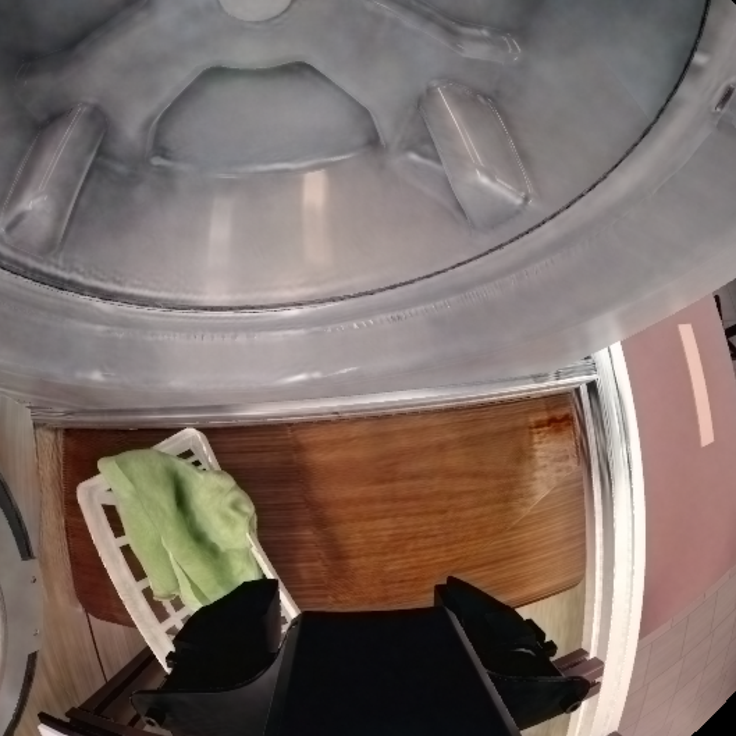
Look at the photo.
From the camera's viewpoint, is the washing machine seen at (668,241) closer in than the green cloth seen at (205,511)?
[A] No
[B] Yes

B

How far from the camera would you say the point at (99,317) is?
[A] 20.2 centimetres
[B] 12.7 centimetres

B

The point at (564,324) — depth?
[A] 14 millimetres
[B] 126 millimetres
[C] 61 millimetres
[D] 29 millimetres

B

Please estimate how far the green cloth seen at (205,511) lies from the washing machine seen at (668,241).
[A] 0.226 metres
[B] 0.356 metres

A

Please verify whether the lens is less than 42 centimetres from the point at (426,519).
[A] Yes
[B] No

A

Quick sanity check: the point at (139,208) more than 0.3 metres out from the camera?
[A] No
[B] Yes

A

